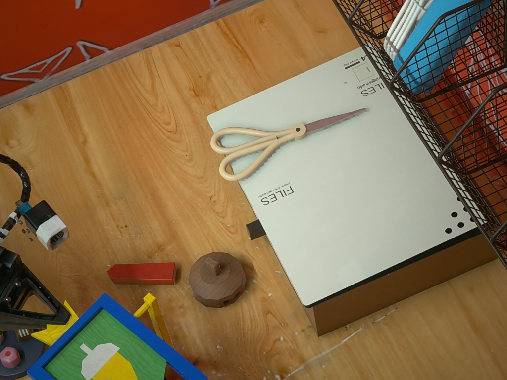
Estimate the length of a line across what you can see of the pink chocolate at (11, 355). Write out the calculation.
True size ~ 2.3 cm
Edge pixels: (3, 364), (17, 350)
Size in the image = sqrt((17 - 3)**2 + (364 - 350)**2) = 20 px
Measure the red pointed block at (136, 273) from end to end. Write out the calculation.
True size ~ 8.7 cm
Edge pixels: (106, 273), (175, 273)
Size in the image = 175 - 106 = 69 px
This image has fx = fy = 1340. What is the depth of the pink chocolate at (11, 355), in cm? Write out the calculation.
Depth = focal length * true size / size in the image = 1340 * 2.3 / 20 = 154.1 cm
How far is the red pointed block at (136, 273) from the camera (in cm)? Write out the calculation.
Depth = focal length * true size / size in the image = 1340 * 8.7 / 69 = 169.0 cm
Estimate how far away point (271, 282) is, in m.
1.65
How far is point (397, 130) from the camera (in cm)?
163.8
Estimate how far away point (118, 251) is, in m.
1.70
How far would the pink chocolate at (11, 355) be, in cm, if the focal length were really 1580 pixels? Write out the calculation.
Depth = focal length * true size / size in the image = 1580 * 2.3 / 20 = 181.7 cm
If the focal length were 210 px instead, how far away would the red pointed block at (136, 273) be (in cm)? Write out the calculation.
Depth = focal length * true size / size in the image = 210 * 8.7 / 69 = 26.5 cm
